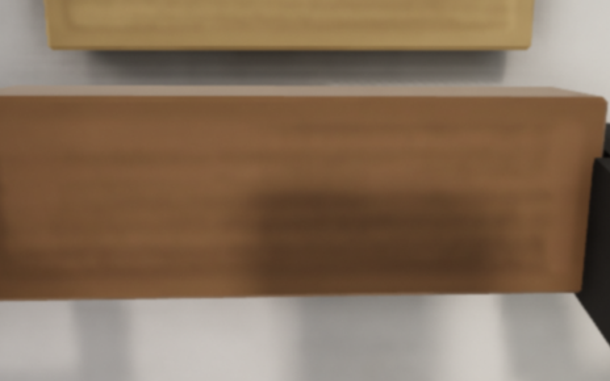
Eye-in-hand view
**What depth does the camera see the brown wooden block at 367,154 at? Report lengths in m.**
0.060 m

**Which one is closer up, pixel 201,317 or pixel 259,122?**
pixel 259,122

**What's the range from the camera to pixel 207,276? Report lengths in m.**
0.063 m

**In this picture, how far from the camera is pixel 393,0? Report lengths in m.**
0.077 m

